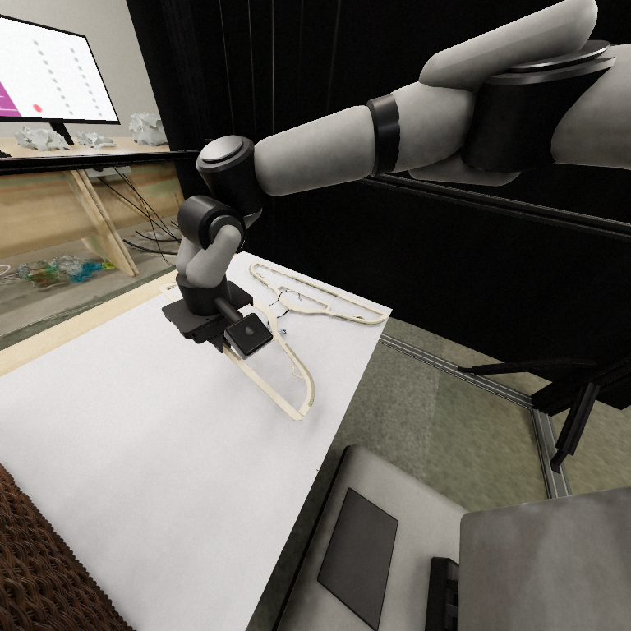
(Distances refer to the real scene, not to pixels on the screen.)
Going straight from the spot at [473, 0] to the spot at [586, 523] covers 138.2cm.
From the camera's viewpoint, the farther of the spot at [586, 523] and the spot at [131, 491] is the spot at [131, 491].
Checking the spot at [299, 452] against the spot at [564, 332], the farther from the camera turns out to be the spot at [564, 332].
